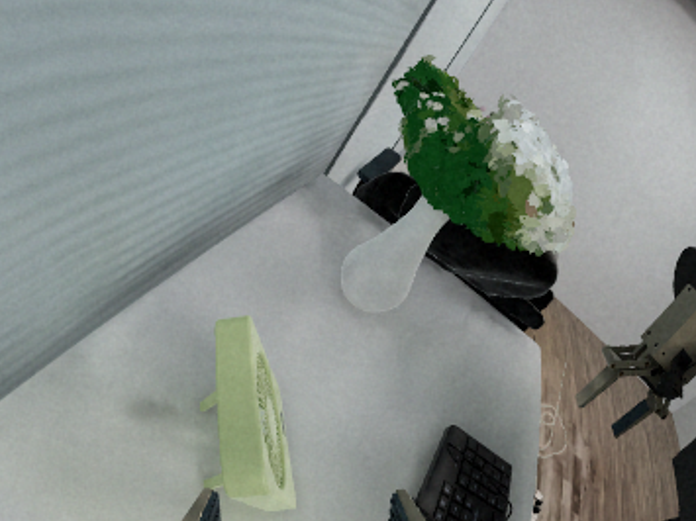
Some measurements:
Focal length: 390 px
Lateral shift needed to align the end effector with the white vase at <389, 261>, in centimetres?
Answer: Something like 10.7 centimetres right.
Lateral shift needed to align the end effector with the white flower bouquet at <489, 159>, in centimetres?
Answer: Something like 18.9 centimetres right.
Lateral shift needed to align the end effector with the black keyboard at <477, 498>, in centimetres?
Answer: Something like 20.9 centimetres right.
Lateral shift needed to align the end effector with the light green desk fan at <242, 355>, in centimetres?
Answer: Something like 4.3 centimetres left.
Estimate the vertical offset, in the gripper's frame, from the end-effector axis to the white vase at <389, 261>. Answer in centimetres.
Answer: Shift 12.7 centimetres up.
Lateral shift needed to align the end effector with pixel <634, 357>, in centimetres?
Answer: Something like 36.1 centimetres right.
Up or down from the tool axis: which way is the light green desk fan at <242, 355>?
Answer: You'd move up.
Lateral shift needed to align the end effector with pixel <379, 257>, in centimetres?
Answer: Something like 9.5 centimetres right.
